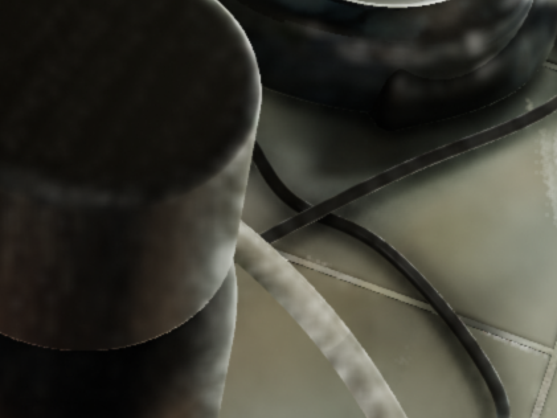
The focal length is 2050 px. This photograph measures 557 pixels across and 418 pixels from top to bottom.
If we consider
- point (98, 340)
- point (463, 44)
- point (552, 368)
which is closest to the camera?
point (98, 340)

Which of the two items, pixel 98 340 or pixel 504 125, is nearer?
pixel 98 340

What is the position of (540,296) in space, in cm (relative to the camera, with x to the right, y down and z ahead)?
(10.3, 3.5, 80.2)

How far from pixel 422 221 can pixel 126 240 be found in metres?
0.442

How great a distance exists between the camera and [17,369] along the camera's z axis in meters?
0.418

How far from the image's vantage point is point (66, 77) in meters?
0.389

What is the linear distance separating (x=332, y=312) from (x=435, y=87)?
13.88 inches

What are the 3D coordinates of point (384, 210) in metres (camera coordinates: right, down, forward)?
(0.042, 0.001, 0.820)

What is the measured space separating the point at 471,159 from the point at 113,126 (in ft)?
1.555

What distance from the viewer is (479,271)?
806 millimetres

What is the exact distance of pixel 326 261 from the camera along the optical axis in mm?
800

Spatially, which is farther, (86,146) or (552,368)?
(552,368)

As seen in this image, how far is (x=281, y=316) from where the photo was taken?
78.0 cm

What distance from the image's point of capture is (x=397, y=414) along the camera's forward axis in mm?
507

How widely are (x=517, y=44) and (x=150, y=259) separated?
48.5 cm

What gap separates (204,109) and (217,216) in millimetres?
23

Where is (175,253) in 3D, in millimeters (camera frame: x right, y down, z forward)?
(-20, 9, 396)

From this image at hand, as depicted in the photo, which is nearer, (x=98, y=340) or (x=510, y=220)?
(x=98, y=340)

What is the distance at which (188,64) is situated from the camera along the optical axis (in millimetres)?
395

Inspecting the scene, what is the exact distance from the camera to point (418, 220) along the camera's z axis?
2.688 feet

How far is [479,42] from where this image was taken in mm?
837

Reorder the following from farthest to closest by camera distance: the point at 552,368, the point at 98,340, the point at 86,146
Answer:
1. the point at 552,368
2. the point at 98,340
3. the point at 86,146

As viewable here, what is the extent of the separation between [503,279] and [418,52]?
0.326 ft
